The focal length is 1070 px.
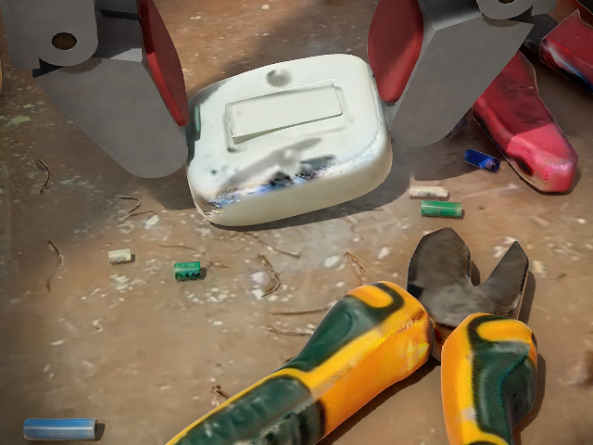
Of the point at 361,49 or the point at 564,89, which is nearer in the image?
the point at 564,89

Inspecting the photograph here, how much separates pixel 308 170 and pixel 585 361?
0.09 metres

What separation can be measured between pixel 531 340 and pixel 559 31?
0.17 metres

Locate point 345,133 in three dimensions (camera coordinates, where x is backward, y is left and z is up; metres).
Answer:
(-0.298, -0.014, 0.025)

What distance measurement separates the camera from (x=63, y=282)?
0.30 meters

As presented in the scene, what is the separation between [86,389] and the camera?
0.27 metres

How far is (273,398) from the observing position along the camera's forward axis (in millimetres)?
236

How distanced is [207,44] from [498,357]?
21.0 centimetres

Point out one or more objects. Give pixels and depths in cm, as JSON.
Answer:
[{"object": "red-handled wire stripper", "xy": [532, 138], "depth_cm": 33.0}, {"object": "dark blue sleeve", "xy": [472, 158], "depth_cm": 33.9}, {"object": "green orange cutters", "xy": [498, 399], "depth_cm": 23.5}, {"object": "green sleeve", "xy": [189, 270], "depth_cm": 29.8}, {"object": "white small switch", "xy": [299, 153], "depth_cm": 29.4}, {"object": "short blue cylinder", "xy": [31, 431], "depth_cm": 25.3}]

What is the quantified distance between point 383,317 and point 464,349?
2.1cm

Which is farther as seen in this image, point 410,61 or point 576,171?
point 576,171

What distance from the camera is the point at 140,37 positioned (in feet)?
0.90

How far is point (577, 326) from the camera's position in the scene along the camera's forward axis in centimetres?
28.3

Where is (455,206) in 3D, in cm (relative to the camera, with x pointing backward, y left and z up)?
(-31.7, -4.7, 0.5)

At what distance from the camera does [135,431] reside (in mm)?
258

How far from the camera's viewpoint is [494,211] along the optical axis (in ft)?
1.06

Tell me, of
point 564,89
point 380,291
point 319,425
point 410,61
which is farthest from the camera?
point 564,89

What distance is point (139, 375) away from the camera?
0.27 metres
